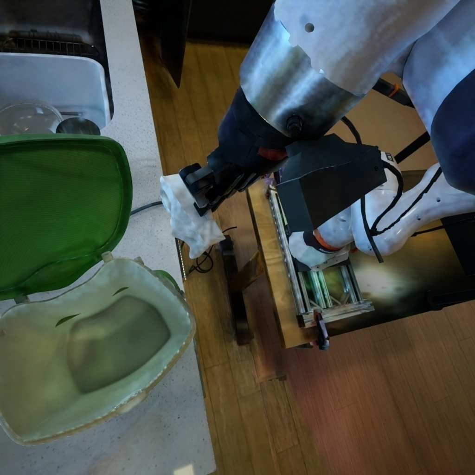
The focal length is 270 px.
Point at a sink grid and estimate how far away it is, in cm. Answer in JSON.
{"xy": [17, 49], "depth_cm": 101.8}
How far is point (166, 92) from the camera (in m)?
2.010
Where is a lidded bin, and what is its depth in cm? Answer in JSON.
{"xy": [68, 224], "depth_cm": 35.2}
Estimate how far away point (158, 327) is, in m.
0.606
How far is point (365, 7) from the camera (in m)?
0.137
